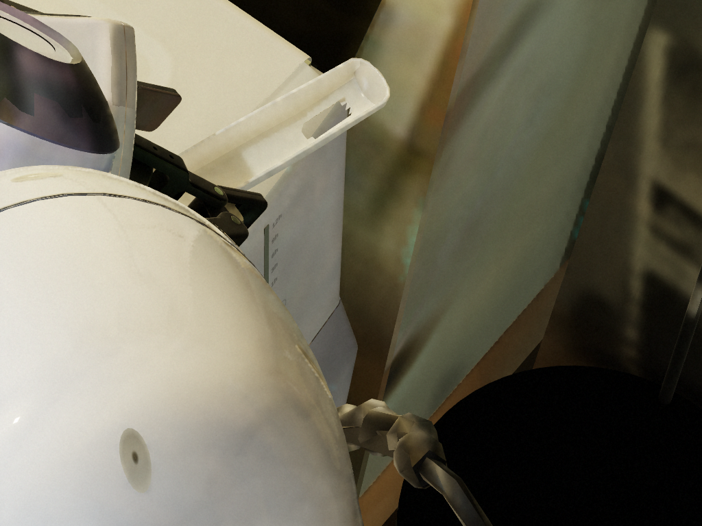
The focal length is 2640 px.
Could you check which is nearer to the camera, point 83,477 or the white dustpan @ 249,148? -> point 83,477
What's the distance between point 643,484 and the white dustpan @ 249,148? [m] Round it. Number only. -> 0.8
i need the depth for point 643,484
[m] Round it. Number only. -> 1.9
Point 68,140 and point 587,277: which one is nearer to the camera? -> point 68,140
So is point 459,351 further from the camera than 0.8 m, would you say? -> Yep.
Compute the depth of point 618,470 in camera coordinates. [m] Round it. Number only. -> 1.9
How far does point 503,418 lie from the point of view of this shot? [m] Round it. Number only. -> 1.9
